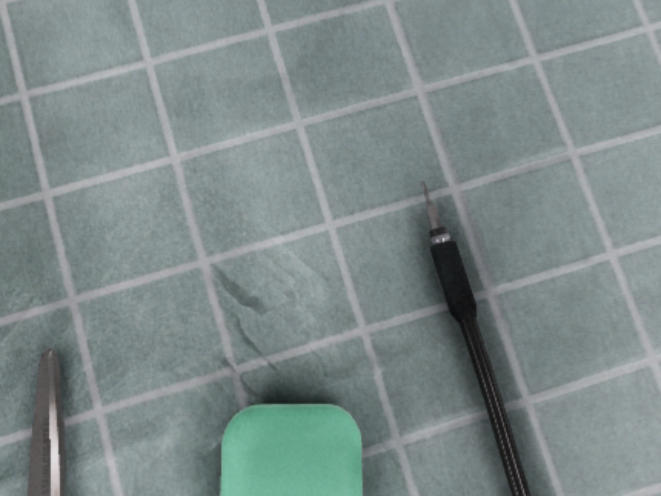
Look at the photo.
How much is the distance from point x=635, y=224 to point x=234, y=493? Measure in m. Roughly is fine. Answer in a sentence. A string stretched from point x=635, y=224 to point x=234, y=493 would measure 0.16 metres.
How far is point x=375, y=300 from where the picture was taken? Measure in m. Roughly is fine. Answer in a sentence. Point x=375, y=300 has a depth from the camera of 0.20 metres.
From the camera's point of view, is point x=234, y=493 or point x=437, y=189 farther away? Answer in a sentence. Of point x=437, y=189 and point x=234, y=493, the one sitting further away is point x=437, y=189.
